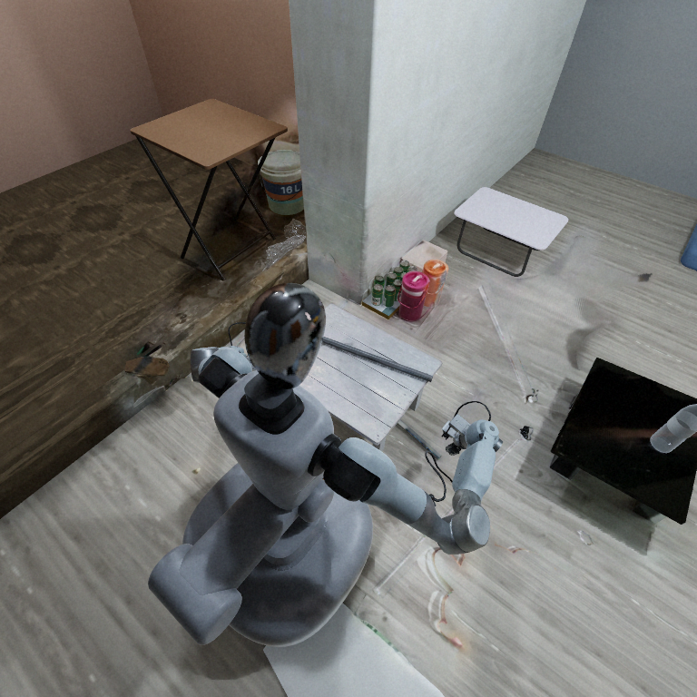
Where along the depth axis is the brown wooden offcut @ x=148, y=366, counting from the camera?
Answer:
around 1.88 meters
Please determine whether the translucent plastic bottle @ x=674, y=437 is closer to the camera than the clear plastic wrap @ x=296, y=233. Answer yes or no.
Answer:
yes
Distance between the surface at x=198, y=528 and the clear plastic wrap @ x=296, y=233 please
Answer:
around 1.74 meters
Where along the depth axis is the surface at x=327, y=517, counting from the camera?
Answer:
around 1.39 meters
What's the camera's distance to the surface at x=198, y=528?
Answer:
around 1.37 meters
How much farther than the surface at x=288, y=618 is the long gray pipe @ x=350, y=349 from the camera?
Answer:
around 0.58 meters
